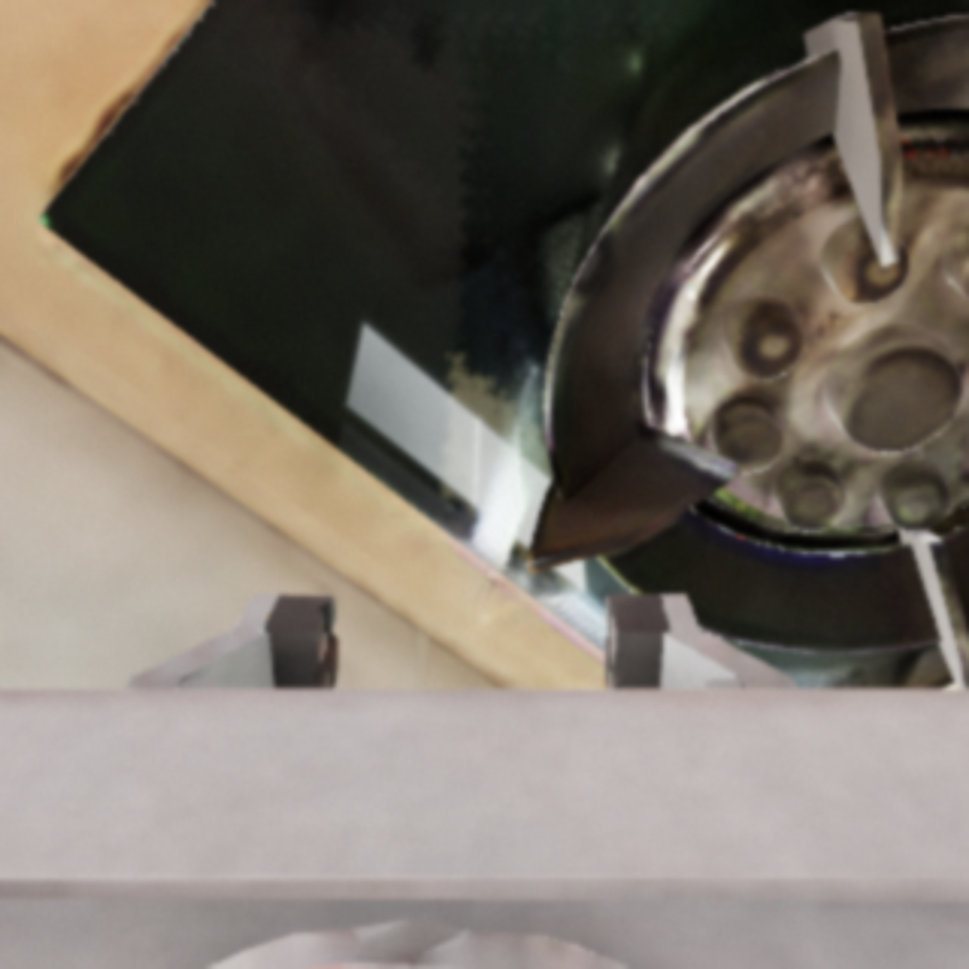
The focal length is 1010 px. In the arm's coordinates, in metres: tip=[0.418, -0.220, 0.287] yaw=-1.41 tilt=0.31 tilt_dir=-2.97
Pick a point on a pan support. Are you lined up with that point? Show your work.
Pan support: at (864, 77)
Going straight down, the gripper lands at: (486, 216)
Offset right in the image: about 0.093 m
Offset up in the image: about 0.065 m
Image right, in the arm's axes = (cos(yaw), sin(yaw)) = (cos(-1.41), sin(-1.41)) = (0.160, -0.987)
Image up, in the arm's axes = (-sin(yaw), cos(yaw)) = (0.987, 0.160)
Move = offset right * image right + offset up * image up = 0.093 * (0.160, -0.987) + 0.065 * (0.987, 0.160) = (0.079, -0.081) m
Target = tip + move = (0.418, -0.220) + (0.079, -0.081) = (0.497, -0.301) m
Distance to move = sqrt(0.079^2 + (-0.081)^2) = 0.113 m
Lined up (within 0.02 m)? 0.113 >= 0.02, so no
